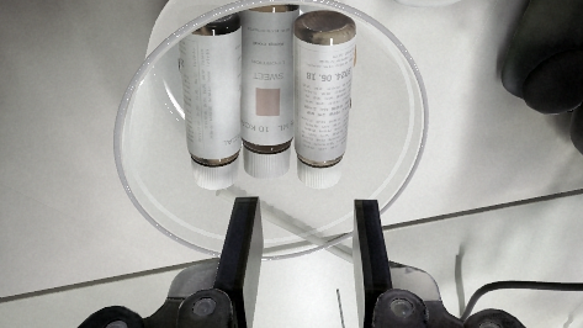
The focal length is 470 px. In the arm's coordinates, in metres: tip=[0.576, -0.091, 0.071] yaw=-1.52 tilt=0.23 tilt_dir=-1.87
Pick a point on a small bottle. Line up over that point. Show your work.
Small bottle: pixel (330, 70)
Spot straight below the gripper: (278, 125)
Offset right in the image ≈ 0.020 m
Offset up in the image ≈ 0.027 m
Image right, in the arm's axes = (cos(yaw), sin(yaw)) = (cos(-1.52), sin(-1.52)) = (0.051, -0.999)
Image up, in the arm's axes = (-sin(yaw), cos(yaw)) = (0.999, 0.051)
Move = offset right * image right + offset up * image up = 0.020 * (0.051, -0.999) + 0.027 * (0.999, 0.051) = (0.028, -0.019) m
Target = tip + move = (0.576, -0.091) + (0.028, -0.019) = (0.604, -0.110) m
Length of the move = sqrt(0.028^2 + (-0.019)^2) = 0.034 m
Already lined up (within 0.02 m)? 0.034 >= 0.02, so no
